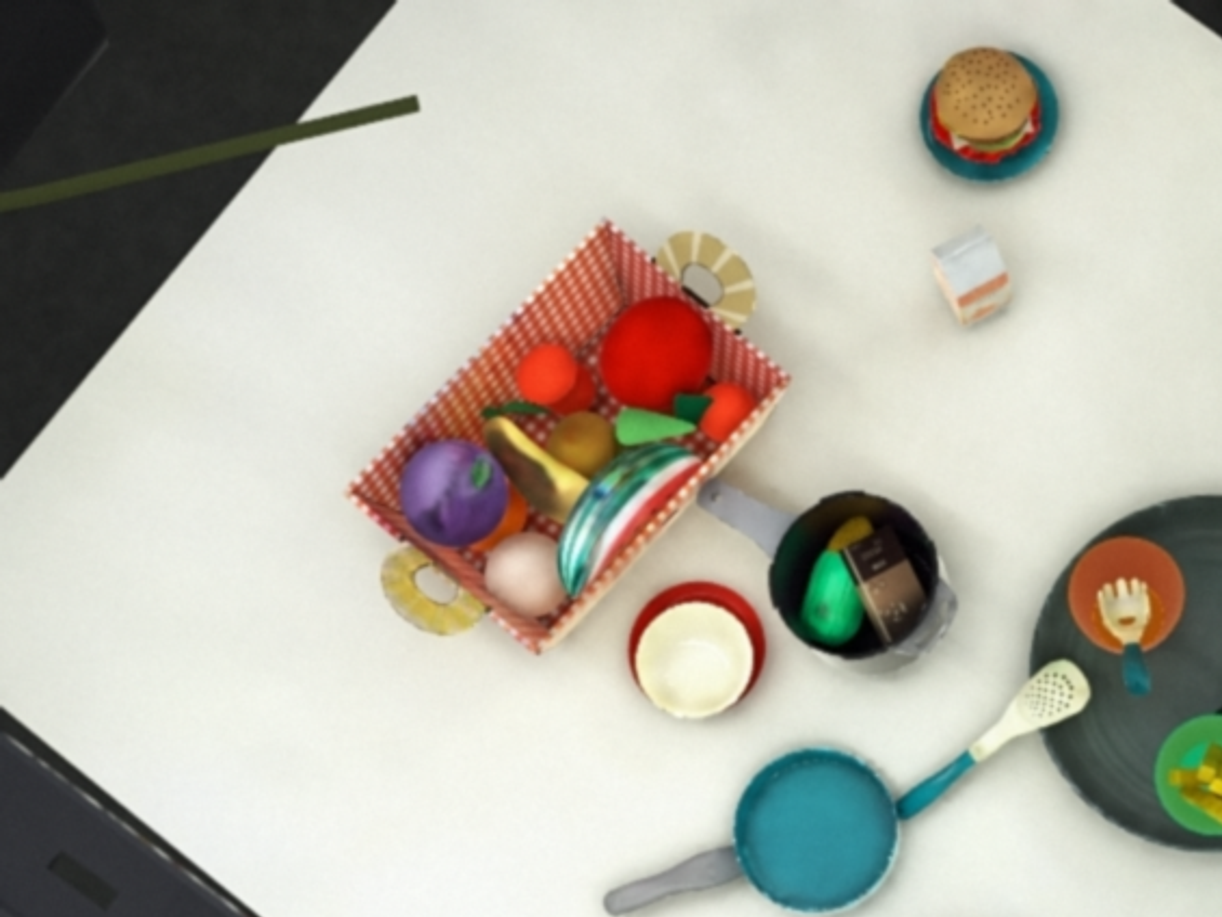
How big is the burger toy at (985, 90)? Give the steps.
True size ~ 8.3 cm
Endpoints: (985, 47), (985, 162)
Size in pixels = 162 - 47 = 115 px
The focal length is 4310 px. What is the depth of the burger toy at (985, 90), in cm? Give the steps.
Distance from the camera = focal length * true size / size in pixels = 4310 * 8.3 / 115 = 311.1 cm
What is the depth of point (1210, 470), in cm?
300.4
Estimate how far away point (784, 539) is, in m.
2.943
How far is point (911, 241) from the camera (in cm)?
306.3
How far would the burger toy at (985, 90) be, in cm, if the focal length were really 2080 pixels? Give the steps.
Distance from the camera = focal length * true size / size in pixels = 2080 * 8.3 / 115 = 150.1 cm
